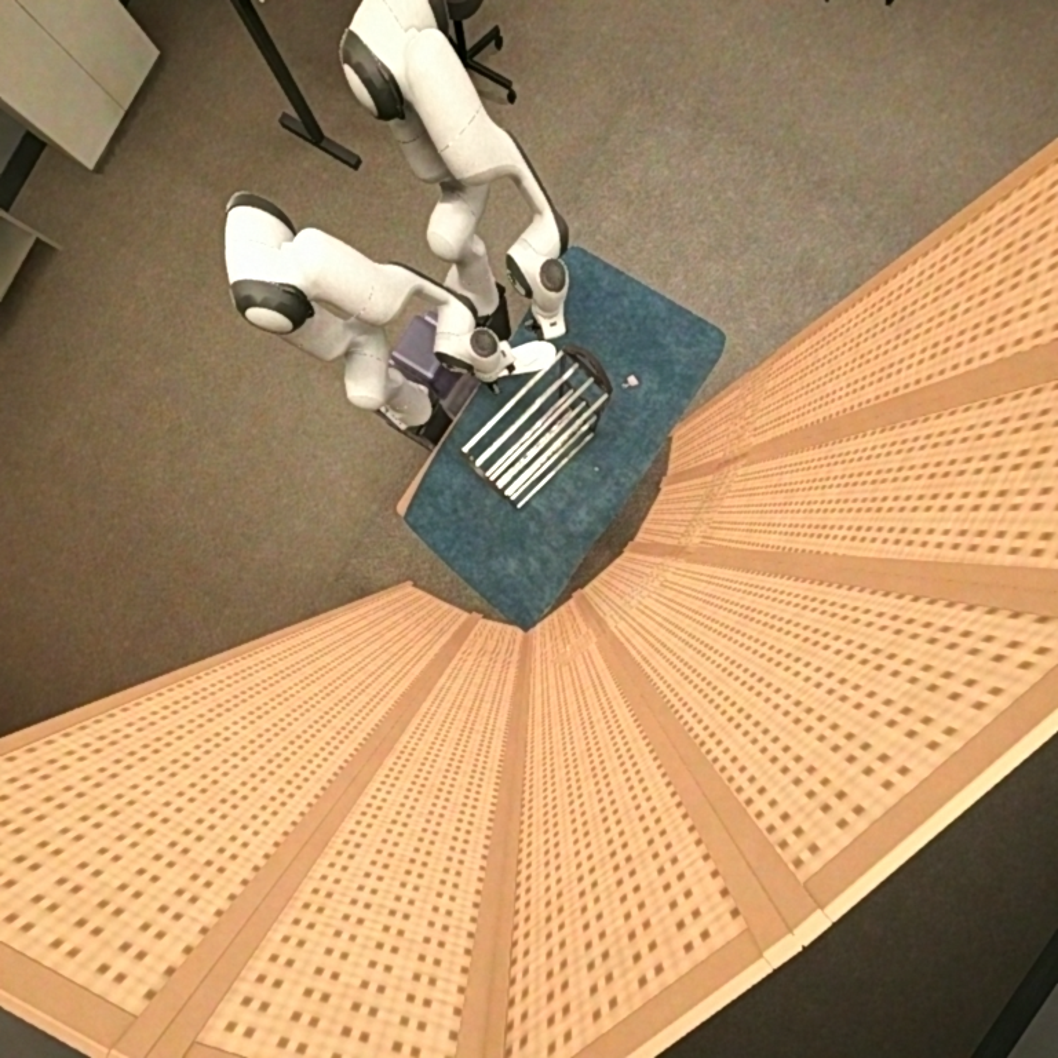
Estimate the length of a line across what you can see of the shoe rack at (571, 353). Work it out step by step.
Actual size ≈ 41.9 cm
Edge pixels: (487, 483), (601, 367)
Size in pixels = √((601 − 487)² + (483 − 367)²) = 163 px
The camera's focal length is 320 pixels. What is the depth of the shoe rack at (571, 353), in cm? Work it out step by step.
Depth = focal length × actual size / size in pixels = 320 × 41.9 / 163 = 82.3 cm
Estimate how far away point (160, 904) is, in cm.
41.9
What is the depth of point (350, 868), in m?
0.53
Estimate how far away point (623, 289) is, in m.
1.23
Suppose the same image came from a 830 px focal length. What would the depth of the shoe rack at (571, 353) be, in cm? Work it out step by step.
Depth = focal length × actual size / size in pixels = 830 × 41.9 / 163 = 213.4 cm
